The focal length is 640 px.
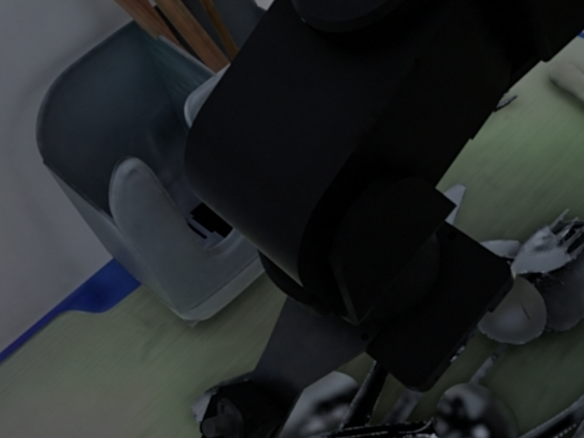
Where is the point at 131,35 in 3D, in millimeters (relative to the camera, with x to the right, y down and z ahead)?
(-88, -101, 362)

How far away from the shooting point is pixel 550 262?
37.5 cm

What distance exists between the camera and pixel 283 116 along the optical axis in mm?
187

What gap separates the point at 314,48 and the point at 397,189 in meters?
0.05

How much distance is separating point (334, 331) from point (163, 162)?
203 millimetres

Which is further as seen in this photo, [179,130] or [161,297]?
[179,130]

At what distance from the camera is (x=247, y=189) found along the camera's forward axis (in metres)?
0.19

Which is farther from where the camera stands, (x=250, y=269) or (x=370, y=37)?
(x=250, y=269)

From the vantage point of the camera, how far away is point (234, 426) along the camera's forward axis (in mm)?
256

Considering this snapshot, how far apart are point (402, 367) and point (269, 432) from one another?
64 millimetres

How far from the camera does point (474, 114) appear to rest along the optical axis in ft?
0.68

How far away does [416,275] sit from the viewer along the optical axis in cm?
24.5

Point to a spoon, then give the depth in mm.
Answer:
(471, 418), 329 mm

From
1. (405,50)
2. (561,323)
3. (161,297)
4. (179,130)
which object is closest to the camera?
(405,50)

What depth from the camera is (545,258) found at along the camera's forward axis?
37.8cm

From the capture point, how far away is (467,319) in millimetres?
251

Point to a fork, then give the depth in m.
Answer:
(542, 252), 0.382 m

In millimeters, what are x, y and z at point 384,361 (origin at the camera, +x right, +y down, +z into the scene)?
(38, 59, 258)

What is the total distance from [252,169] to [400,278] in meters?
0.08
